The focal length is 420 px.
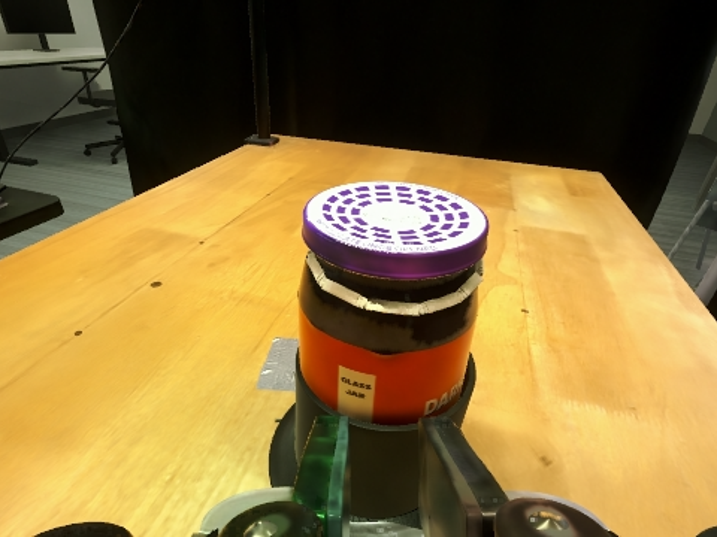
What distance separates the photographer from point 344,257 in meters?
0.13

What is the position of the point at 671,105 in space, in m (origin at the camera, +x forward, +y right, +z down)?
(0.681, 0.506, -0.265)

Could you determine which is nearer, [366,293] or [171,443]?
[366,293]

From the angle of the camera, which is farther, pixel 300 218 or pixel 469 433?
pixel 300 218

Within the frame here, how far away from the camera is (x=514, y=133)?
28.64 inches

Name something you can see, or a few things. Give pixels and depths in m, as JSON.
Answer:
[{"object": "thin band", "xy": [433, 306], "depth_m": 0.132}, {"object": "jar", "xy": [414, 354], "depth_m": 0.138}]

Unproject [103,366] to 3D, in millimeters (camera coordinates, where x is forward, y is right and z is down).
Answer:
(259, -161, 62)

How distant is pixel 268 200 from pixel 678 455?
1.451ft

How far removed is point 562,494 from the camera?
0.20 metres

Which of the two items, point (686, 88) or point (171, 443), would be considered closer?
point (171, 443)

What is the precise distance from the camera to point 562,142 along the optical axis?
2.368ft

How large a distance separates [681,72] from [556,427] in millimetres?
696

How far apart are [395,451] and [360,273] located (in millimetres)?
74

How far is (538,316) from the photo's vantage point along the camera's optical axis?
33.0 cm

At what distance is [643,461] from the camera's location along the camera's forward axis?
22.2 centimetres

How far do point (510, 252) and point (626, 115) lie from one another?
0.46m

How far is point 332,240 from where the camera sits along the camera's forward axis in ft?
0.42

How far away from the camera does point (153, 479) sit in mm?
198
